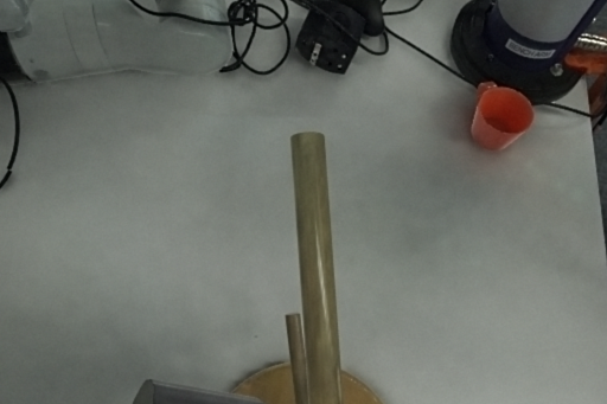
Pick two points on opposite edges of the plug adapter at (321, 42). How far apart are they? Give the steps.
Actual span ~ 6.4 cm
Endpoints: (301, 28), (350, 63)
Span in pixels = sqrt((350 - 301)**2 + (63 - 28)**2) = 60 px
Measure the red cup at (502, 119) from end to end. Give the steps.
Actual span ~ 6.5 cm
Endpoints: (499, 150), (507, 87)
Span in pixels = sqrt((507 - 499)**2 + (150 - 87)**2) = 64 px
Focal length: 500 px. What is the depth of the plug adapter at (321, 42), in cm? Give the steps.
Depth = focal length * actual span / span in pixels = 500 * 6.4 / 60 = 53.3 cm
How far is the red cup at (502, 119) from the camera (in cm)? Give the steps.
Depth = focal length * actual span / span in pixels = 500 * 6.5 / 64 = 50.8 cm
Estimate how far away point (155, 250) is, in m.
0.465
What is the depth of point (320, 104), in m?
0.545
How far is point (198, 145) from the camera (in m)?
0.513
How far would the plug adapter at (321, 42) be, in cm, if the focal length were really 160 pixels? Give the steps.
Depth = focal length * actual span / span in pixels = 160 * 6.4 / 60 = 17.1 cm
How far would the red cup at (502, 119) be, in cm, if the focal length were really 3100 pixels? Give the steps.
Depth = focal length * actual span / span in pixels = 3100 * 6.5 / 64 = 314.8 cm
